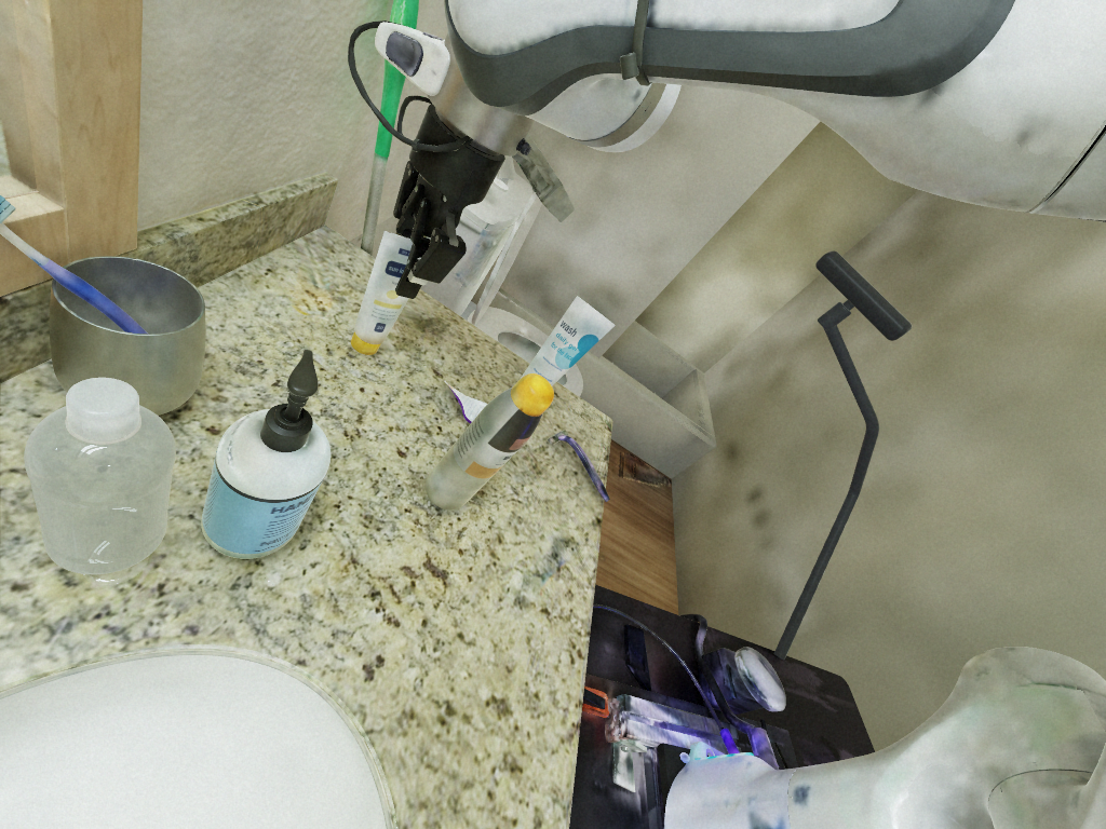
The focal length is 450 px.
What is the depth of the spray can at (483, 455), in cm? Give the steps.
True size ~ 5.1 cm
Endpoints: (462, 433), (498, 470)
Apparent size = sqrt((498 - 462)**2 + (470 - 433)**2) = 52 px
Distance = focal length * true size / apparent size = 450 * 5.1 / 52 = 44.1 cm
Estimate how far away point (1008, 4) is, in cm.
16.2
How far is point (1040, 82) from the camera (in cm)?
17.3
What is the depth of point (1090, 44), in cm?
16.5
